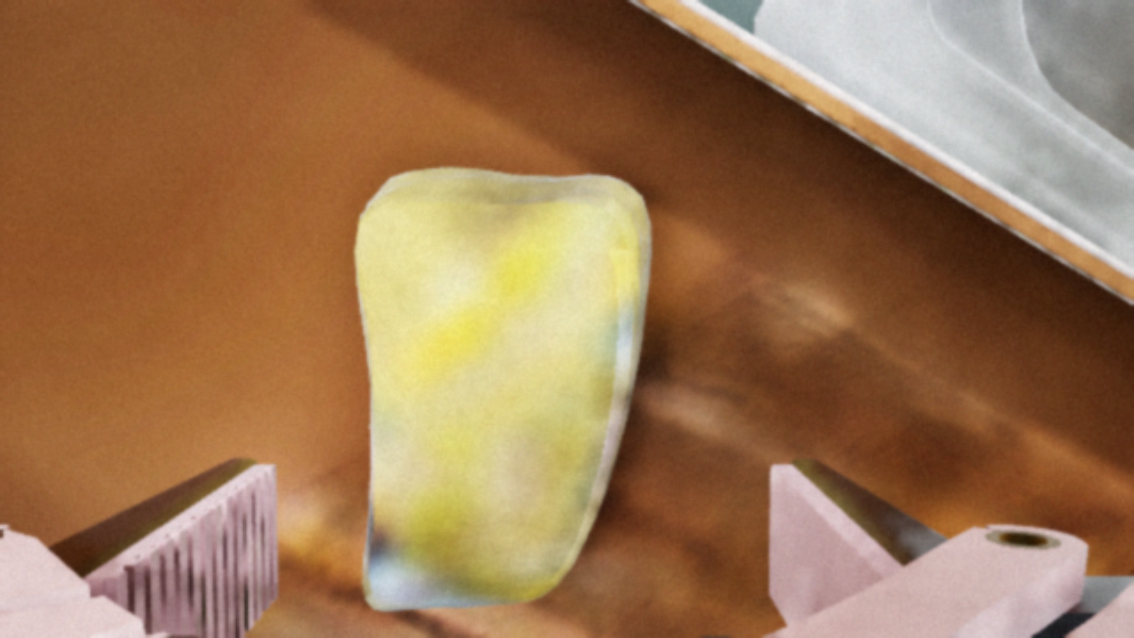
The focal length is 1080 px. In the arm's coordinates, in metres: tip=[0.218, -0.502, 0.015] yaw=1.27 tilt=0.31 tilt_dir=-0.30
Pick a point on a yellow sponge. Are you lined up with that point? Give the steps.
Yellow sponge: at (504, 380)
Going straight down, the gripper lands at: (537, 351)
Error right in the picture ~ -0.007 m
Error up in the picture ~ -0.007 m
Picture right, in the arm's axes = (cos(yaw), sin(yaw)) = (cos(1.27), sin(1.27)) = (0.296, 0.955)
Picture up, in the arm's axes = (-sin(yaw), cos(yaw)) = (-0.955, 0.296)
Move = error right * picture right + error up * picture up = -0.007 * (0.296, 0.955) + (-0.007) * (-0.955, 0.296) = (0.005, -0.009) m
Goal = tip + move = (0.218, -0.502) + (0.005, -0.009) = (0.223, -0.511) m
Length of the move = sqrt(0.005**2 + (-0.009)**2) = 0.010 m
Lined up (within 0.02 m)? 0.010 < 0.02, so yes
